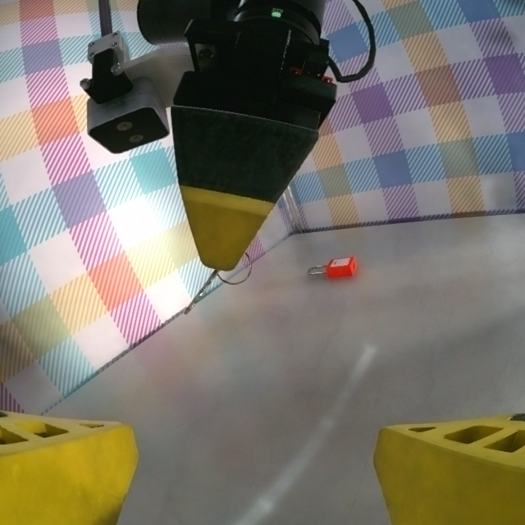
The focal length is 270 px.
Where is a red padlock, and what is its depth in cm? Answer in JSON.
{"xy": [342, 263], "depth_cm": 44.3}
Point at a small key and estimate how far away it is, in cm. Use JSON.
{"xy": [202, 292], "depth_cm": 12.9}
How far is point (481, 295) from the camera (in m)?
0.254
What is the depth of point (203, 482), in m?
0.174
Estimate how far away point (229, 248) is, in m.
0.108
